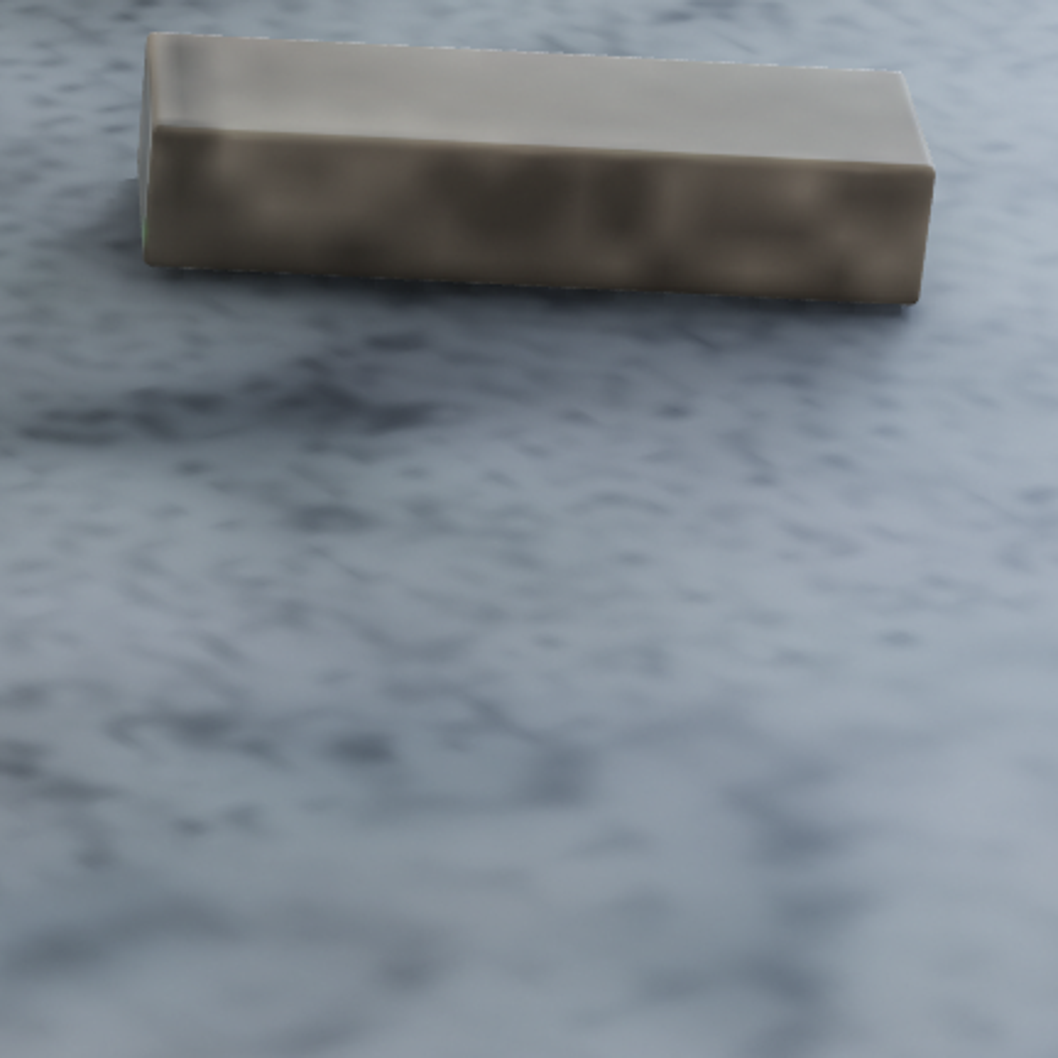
In camera coordinates, the wooden block has a depth of 63.4 cm.
The real-world length of the wooden block comes to approximately 7.6 cm.
